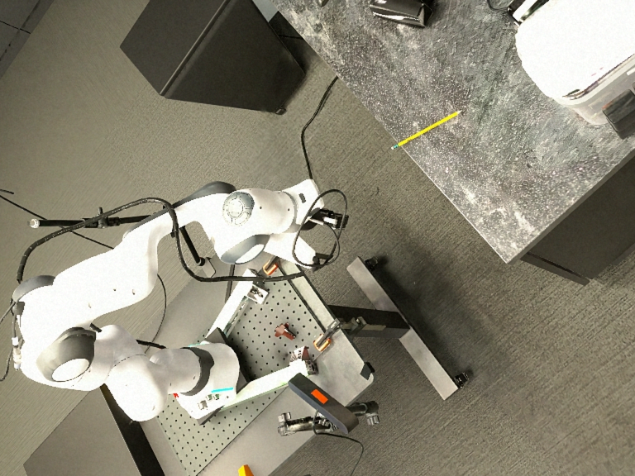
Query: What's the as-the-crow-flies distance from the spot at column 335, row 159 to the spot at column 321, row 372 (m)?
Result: About 1.21 m
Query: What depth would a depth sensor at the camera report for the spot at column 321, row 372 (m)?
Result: About 1.81 m
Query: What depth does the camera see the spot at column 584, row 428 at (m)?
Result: About 2.18 m
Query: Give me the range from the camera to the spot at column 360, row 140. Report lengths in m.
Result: About 2.76 m
